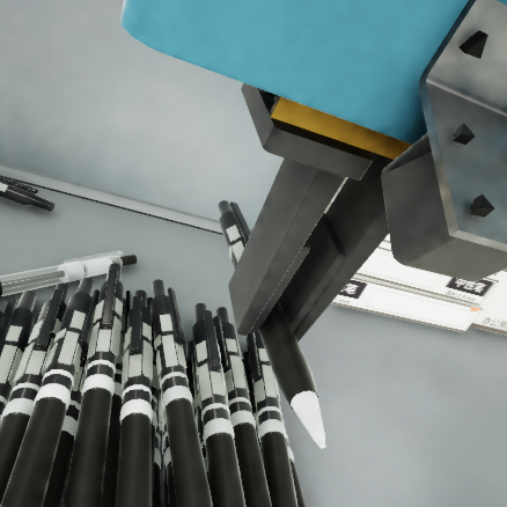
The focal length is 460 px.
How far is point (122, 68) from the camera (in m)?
0.330
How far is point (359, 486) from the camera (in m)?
0.210
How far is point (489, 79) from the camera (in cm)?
9.4
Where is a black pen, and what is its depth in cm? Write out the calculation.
Position in the image: (294, 375)
Opposite edges: (277, 384), (310, 369)
Size in the image = sqrt((310 - 277)**2 + (384 - 369)**2) = 36 px
Actual size ~ 1.0 cm
Depth = focal length * actual size / size in the image = 460 * 1.0 / 36 = 12.8 cm
